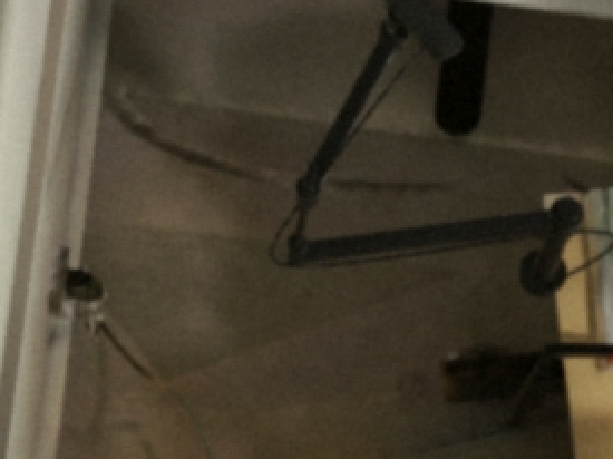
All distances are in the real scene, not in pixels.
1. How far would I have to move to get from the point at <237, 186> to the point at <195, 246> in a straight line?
0.4 ft
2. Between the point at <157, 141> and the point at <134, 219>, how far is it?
0.4 ft
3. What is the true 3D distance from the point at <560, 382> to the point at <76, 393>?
3.2 ft
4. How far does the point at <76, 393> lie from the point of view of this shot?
18.6 ft
